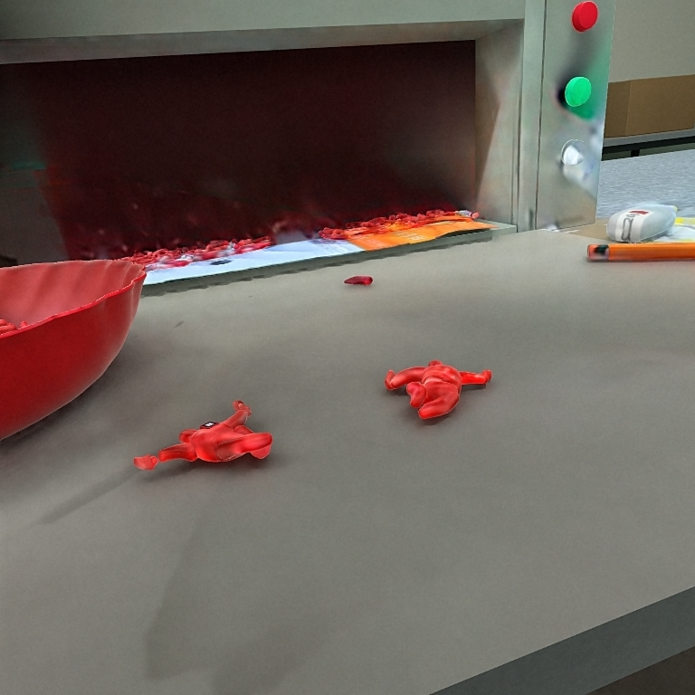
Q: Quick one: the flattened printed carton located at (194, 271) or the orange bar located at (598, 253), which is farther out from the camera?
A: flattened printed carton
Q: Please report the distance between the lens and point (246, 71). Use millimetres.
A: 508
Q: Could you work out the distance between the flattened printed carton located at (194, 271) and the white glue bottle located at (654, 222)? Use millimetres.
A: 444
Q: Any idea how far point (48, 199) is from the orange bar located at (598, 253)? Use millimetres.
A: 519
Q: Compared with point (31, 309), is the white glue bottle located at (654, 222) closer to the camera?
A: No.
Q: How far does the camera sit from point (303, 88)? Use millimetres.
A: 530
